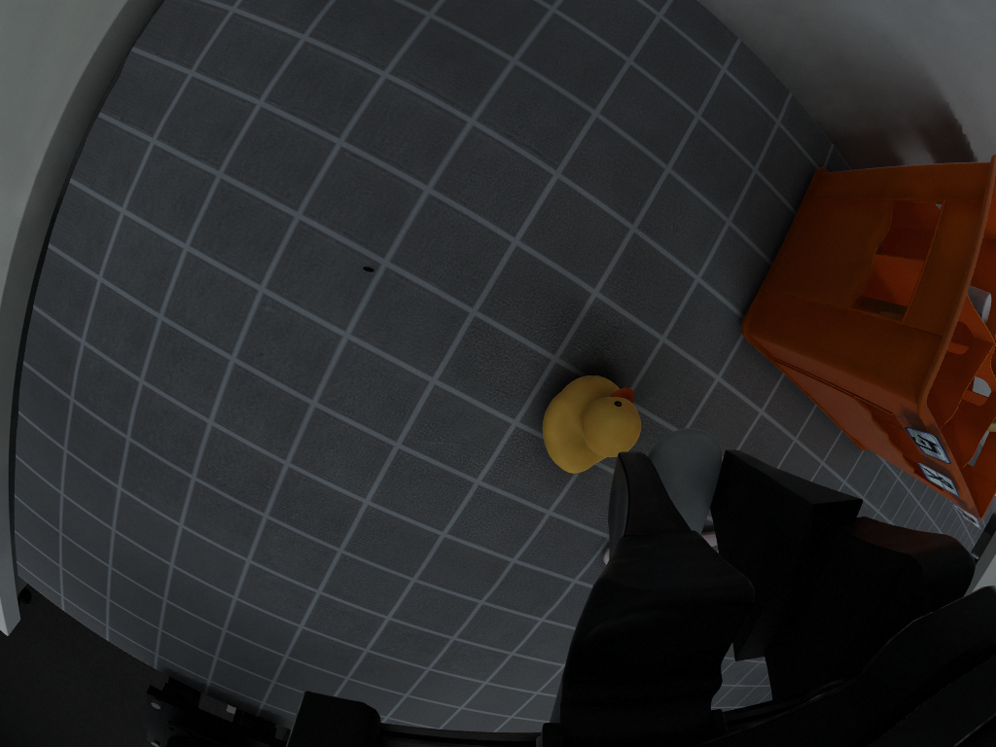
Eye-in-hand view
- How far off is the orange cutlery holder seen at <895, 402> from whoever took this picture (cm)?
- 14.4 centimetres
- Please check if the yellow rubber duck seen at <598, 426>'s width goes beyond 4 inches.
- no
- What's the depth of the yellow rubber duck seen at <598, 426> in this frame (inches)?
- 7.8 inches
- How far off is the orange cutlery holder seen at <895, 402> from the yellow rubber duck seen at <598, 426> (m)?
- 0.136 metres
